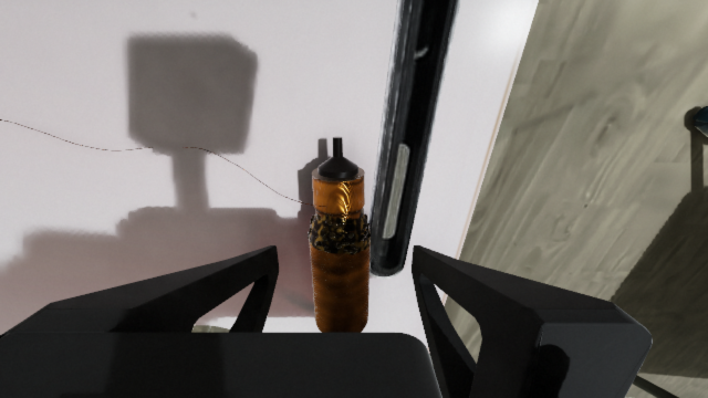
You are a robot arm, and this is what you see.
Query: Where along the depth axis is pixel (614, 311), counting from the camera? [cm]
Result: about 4.5 centimetres
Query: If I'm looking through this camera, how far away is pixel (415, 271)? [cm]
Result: about 11.6 centimetres
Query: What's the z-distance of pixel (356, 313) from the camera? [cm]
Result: about 12.6 centimetres
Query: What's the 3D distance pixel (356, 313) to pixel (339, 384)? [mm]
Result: about 97 millimetres
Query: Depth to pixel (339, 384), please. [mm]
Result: about 34 millimetres
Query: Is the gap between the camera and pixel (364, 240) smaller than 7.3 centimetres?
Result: nope
